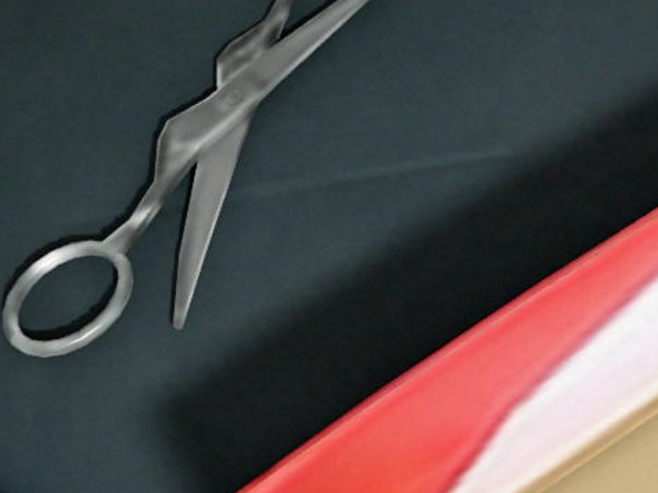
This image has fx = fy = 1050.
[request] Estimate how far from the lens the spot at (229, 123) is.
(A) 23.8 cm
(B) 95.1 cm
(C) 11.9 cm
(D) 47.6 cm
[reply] A
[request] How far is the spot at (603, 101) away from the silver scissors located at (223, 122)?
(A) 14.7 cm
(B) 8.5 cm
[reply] B
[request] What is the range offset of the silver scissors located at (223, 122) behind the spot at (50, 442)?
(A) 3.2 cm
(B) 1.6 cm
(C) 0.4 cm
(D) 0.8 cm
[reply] A
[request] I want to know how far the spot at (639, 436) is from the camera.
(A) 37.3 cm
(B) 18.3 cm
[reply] B
